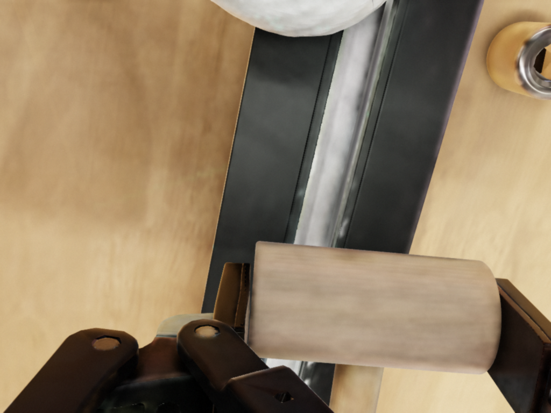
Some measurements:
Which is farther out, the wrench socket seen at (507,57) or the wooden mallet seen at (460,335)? the wrench socket
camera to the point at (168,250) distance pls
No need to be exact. approximately 26 cm
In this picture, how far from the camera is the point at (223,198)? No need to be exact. approximately 20 cm
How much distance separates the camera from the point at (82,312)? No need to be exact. approximately 27 cm
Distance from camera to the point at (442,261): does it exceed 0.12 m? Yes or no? yes
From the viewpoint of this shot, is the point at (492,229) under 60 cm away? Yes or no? yes
